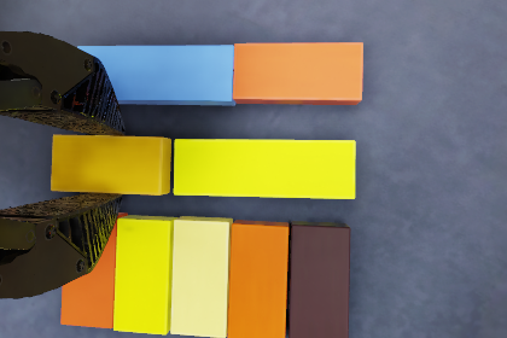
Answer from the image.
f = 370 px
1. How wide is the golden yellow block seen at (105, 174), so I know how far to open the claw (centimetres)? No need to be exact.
A grasp on the golden yellow block seen at (105, 174) requires a jaw opening of about 3cm.
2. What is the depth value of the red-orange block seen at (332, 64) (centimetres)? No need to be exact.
From where the picture was taken, the red-orange block seen at (332, 64) is about 18cm away.
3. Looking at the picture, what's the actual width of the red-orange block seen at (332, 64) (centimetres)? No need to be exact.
Edge to edge, the red-orange block seen at (332, 64) spans 3cm.
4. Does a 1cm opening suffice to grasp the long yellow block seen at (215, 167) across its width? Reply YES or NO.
NO
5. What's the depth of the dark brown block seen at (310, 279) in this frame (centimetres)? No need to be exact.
The camera sees the dark brown block seen at (310, 279) at a depth of 18cm.
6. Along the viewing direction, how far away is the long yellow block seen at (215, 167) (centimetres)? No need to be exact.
The long yellow block seen at (215, 167) sits 19cm from the camera.
